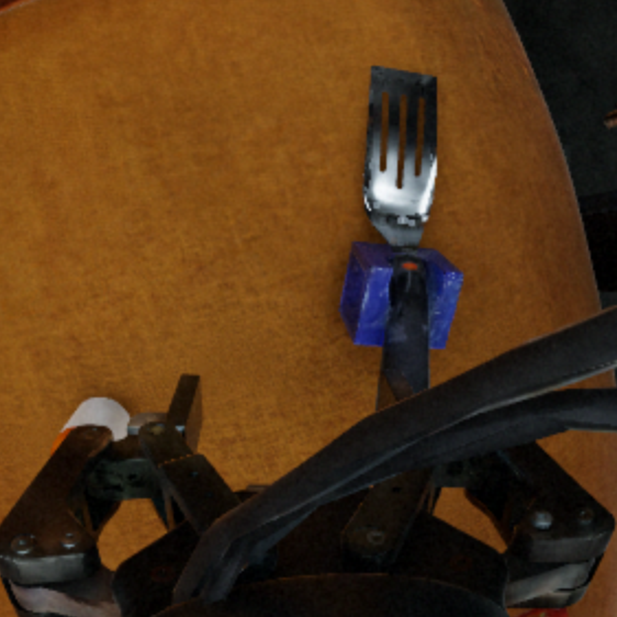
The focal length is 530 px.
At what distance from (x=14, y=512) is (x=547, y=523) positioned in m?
0.12

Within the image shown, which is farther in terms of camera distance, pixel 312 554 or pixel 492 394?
pixel 312 554

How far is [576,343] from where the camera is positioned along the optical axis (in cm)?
4.0

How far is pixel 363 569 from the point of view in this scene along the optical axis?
0.10 meters

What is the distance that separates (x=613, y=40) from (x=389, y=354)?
0.96m

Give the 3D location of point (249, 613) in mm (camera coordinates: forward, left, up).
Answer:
(66, 7, -43)

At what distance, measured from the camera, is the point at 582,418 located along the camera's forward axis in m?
0.05

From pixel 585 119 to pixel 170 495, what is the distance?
94.4 cm

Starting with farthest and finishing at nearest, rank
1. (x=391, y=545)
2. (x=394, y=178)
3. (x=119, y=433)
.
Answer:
1. (x=394, y=178)
2. (x=119, y=433)
3. (x=391, y=545)

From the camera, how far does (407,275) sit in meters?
0.26

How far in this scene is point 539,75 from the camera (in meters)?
0.79

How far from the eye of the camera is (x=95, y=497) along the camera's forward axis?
0.14 meters

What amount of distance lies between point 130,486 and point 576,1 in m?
1.07

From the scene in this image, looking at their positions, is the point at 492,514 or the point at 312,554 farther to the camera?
the point at 492,514

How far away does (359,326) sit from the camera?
253mm

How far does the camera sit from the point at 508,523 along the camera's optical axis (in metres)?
0.14

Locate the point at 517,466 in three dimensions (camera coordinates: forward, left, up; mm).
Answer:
(133, -56, -45)
